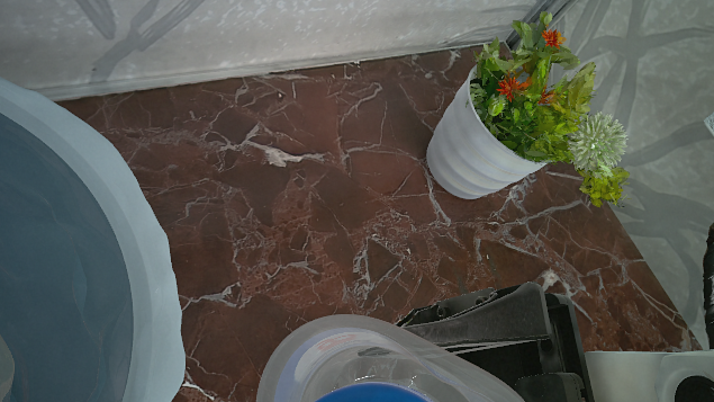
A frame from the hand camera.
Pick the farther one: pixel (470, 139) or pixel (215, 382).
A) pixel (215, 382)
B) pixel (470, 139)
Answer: B) pixel (470, 139)
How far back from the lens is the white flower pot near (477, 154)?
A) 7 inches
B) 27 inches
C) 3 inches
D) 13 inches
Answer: B) 27 inches
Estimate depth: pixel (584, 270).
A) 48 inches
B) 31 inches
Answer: B) 31 inches
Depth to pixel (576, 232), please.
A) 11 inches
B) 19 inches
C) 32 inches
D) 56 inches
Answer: C) 32 inches
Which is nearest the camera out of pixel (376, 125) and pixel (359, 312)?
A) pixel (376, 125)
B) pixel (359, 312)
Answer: B) pixel (359, 312)
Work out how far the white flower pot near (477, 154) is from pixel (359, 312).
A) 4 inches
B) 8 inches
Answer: B) 8 inches
